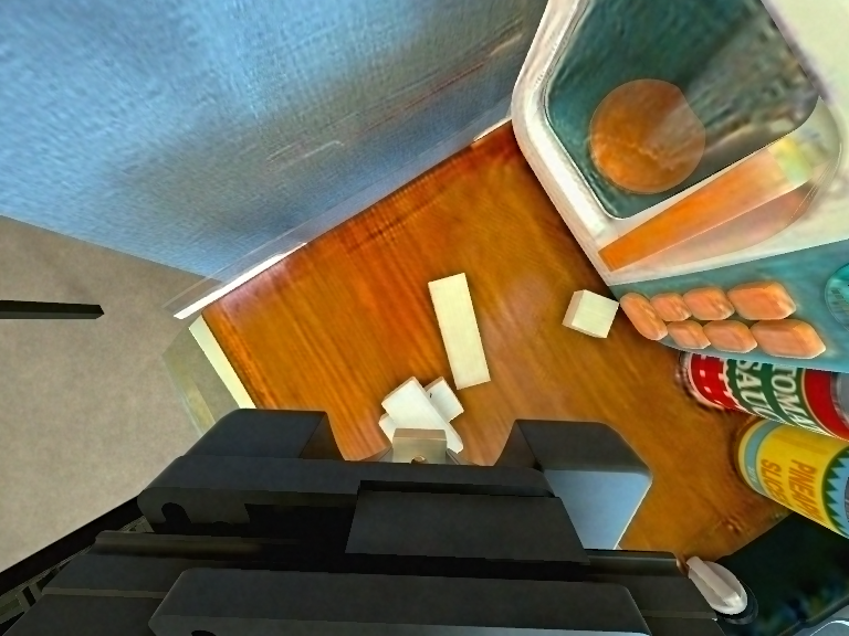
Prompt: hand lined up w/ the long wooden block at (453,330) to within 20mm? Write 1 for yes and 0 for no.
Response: 0

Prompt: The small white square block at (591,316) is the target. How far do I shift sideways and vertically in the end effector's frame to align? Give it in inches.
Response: Go 5.2in to the right and 2.2in up.

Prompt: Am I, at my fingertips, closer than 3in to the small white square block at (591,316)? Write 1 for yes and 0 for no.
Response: 0

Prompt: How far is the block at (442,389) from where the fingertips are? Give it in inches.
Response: Around 2.3in to the block at (442,389).

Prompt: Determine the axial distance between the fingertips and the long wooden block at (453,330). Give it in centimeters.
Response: About 7.6cm along the axis.

